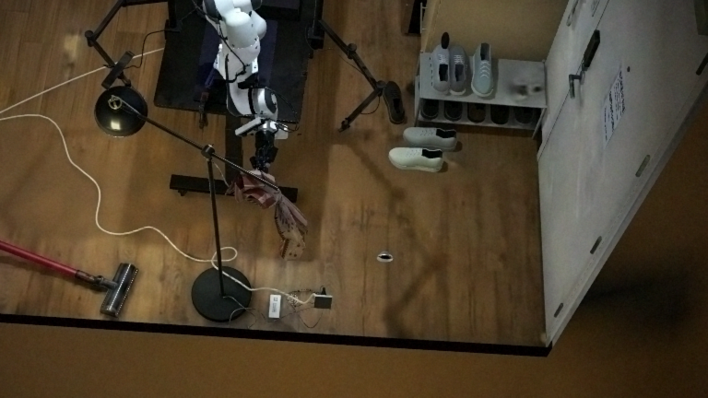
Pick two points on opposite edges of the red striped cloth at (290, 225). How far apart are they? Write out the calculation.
True span ≈ 25.0 cm
Endpoints: (287, 199), (295, 260)
Span in the image = √((295 - 287)² + (260 - 199)²) = 62 px
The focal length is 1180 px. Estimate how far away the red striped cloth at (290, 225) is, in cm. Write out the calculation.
Depth = focal length × true span / span in the image = 1180 × 25.0 / 62 = 475.8 cm
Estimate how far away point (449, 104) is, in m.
5.82
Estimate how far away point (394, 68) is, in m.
6.13
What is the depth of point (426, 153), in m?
5.82
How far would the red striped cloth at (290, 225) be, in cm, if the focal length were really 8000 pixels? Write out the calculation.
Depth = focal length × true span / span in the image = 8000 × 25.0 / 62 = 3225.8 cm
